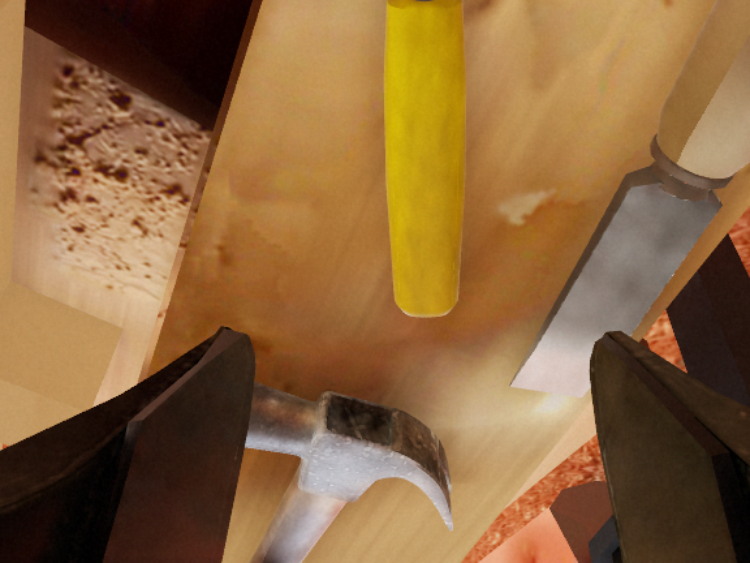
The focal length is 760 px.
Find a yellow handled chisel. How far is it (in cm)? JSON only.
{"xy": [425, 44], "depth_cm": 20.0}
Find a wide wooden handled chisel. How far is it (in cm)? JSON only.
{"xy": [642, 235], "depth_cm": 24.4}
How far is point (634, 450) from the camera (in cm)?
11.9
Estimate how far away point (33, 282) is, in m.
0.54
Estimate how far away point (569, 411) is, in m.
0.33
